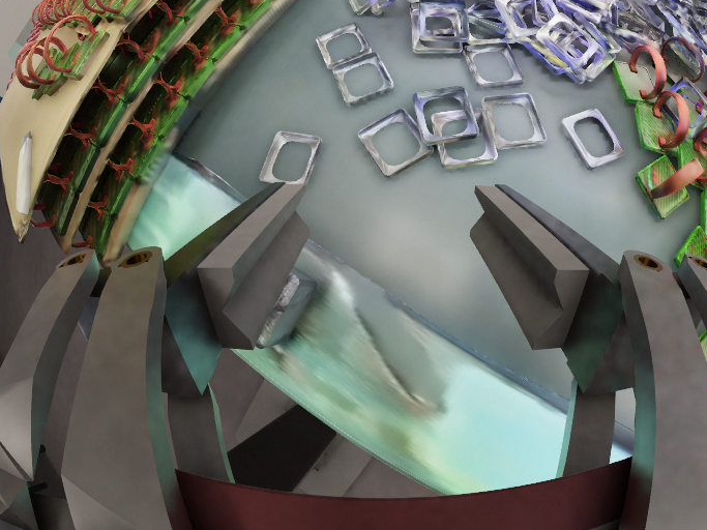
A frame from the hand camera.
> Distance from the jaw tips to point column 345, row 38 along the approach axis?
20.5 cm
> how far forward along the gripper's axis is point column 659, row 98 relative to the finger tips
11.0 cm
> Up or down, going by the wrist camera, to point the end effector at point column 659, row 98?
Up
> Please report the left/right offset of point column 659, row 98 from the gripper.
Right by 22.7 cm
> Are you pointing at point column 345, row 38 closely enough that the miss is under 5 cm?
No
